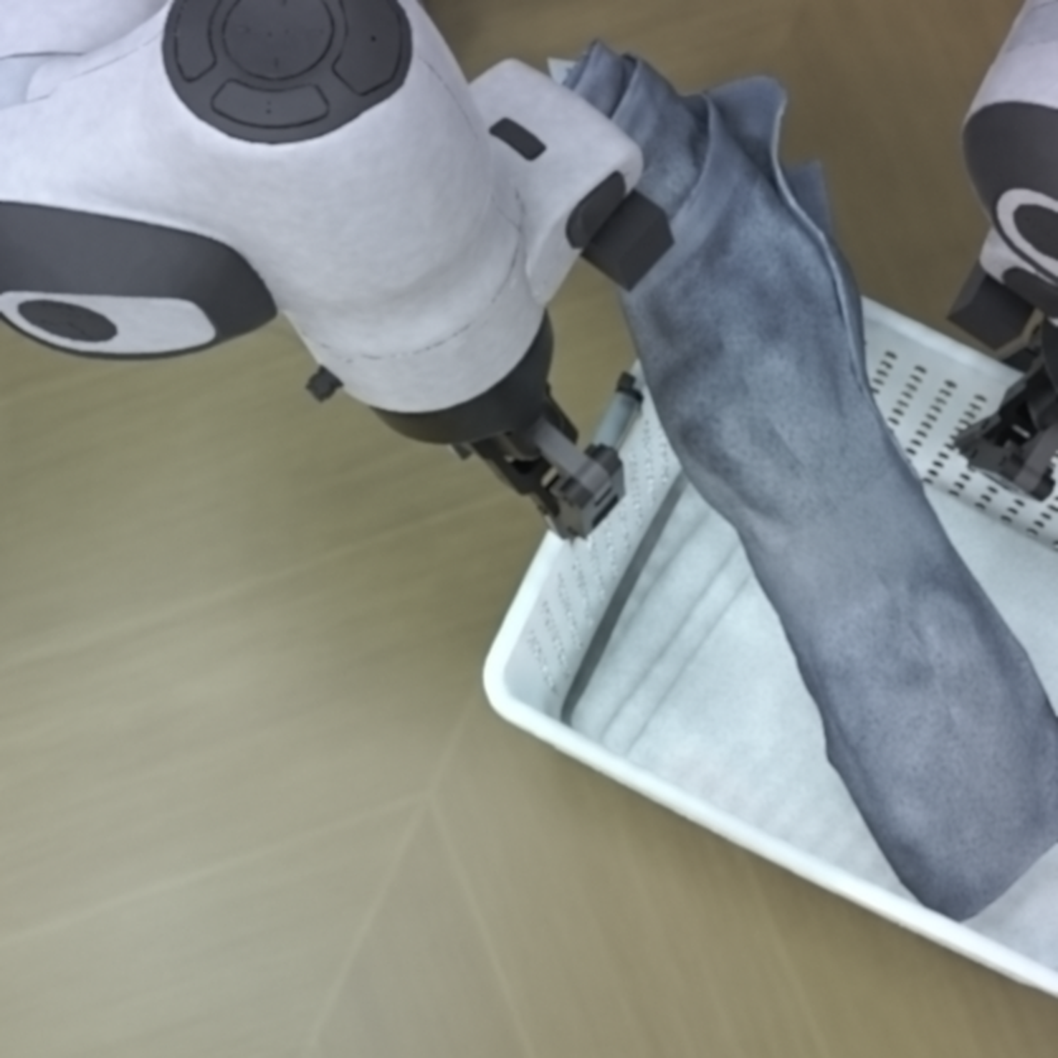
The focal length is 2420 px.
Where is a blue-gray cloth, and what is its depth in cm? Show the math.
Pixel: (835, 491)
Opposite edges: (640, 57), (998, 898)
Size in pixels = √((998 - 640)² + (898 - 57)²) = 914 px
Physical size ≈ 41.9 cm
Distance from the camera = focal length × physical size / size in pixels = 2420 × 41.9 / 914 = 110.9 cm
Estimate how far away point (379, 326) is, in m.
0.785
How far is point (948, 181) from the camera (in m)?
1.371
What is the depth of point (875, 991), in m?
1.269
